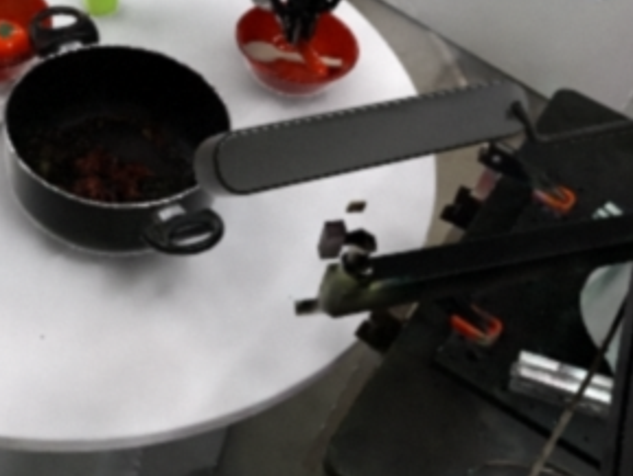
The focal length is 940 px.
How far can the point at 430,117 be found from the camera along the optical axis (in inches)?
18.40

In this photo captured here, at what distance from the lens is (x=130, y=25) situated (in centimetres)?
125.1

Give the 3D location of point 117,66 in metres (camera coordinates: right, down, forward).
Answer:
(-0.235, -0.200, 1.085)

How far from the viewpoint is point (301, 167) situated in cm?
43.8

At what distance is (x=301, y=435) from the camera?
5.751 feet

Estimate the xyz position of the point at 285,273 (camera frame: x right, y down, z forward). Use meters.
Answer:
(-0.036, 0.039, 1.047)

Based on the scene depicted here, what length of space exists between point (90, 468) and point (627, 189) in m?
1.005

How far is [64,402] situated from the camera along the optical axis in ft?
2.919

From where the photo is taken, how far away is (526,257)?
0.556 meters

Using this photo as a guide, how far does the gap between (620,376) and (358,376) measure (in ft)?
1.468

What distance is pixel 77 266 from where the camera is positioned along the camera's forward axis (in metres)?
0.990

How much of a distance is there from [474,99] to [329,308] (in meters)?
0.140

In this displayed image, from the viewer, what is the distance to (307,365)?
3.213 feet

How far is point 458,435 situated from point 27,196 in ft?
1.599
